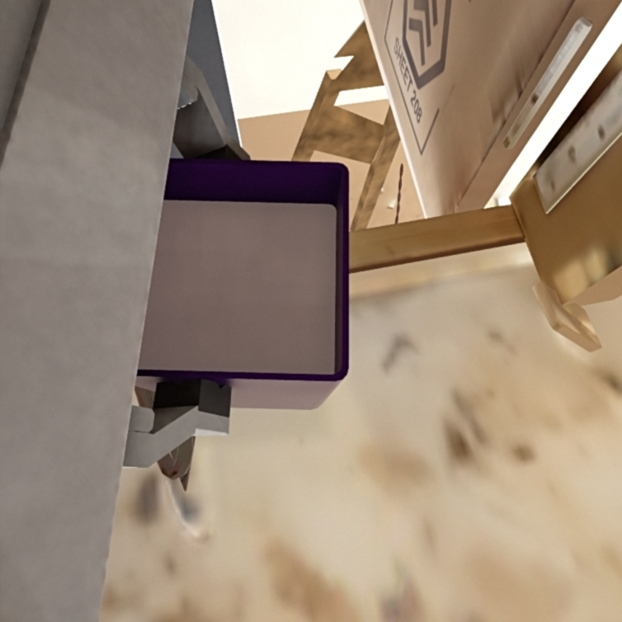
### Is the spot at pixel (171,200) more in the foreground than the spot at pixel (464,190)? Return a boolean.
True

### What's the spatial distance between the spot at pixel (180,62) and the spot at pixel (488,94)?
21.4 cm.

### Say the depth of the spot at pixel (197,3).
60.1 cm.

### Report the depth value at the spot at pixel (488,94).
28.2 cm.

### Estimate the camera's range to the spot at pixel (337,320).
15.3 cm.

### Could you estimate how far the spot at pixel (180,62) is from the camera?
13.4 cm.

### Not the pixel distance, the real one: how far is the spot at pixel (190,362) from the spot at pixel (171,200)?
6.3 cm.

